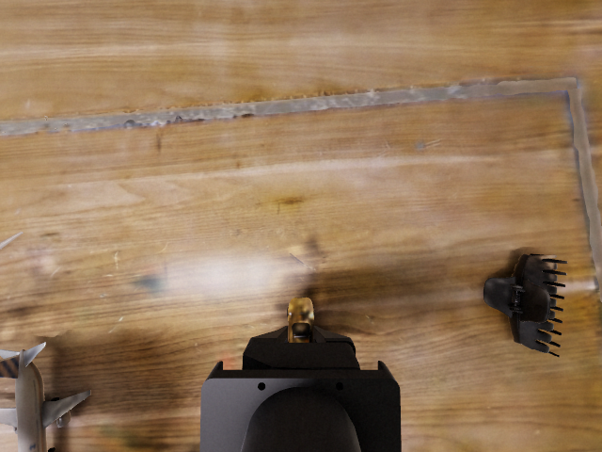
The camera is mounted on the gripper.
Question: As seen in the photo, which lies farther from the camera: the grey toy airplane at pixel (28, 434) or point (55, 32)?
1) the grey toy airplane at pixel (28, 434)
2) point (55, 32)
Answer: 2

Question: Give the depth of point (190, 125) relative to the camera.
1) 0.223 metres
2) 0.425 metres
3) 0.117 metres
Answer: 1

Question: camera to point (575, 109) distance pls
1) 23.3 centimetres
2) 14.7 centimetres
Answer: 1

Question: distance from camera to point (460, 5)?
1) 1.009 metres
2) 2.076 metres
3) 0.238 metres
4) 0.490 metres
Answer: 3

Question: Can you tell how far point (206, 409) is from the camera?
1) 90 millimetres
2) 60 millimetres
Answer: 1

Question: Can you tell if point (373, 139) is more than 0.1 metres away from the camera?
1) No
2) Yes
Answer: 2

